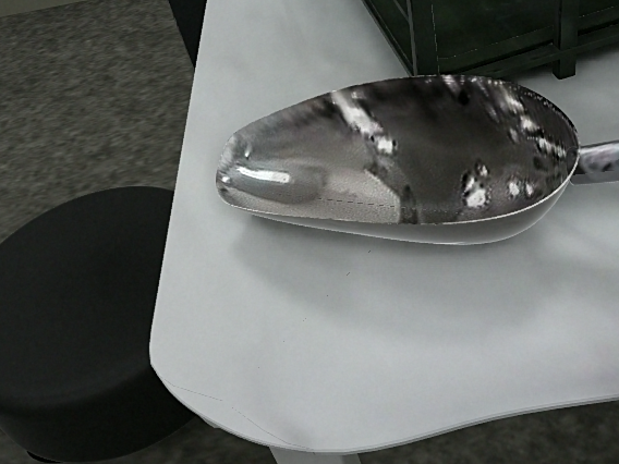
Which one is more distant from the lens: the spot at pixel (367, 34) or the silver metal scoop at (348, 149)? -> spot at pixel (367, 34)
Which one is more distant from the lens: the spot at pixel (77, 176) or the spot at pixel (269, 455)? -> spot at pixel (77, 176)
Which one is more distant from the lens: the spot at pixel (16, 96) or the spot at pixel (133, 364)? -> spot at pixel (16, 96)
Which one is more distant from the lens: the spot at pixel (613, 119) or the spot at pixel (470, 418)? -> spot at pixel (613, 119)
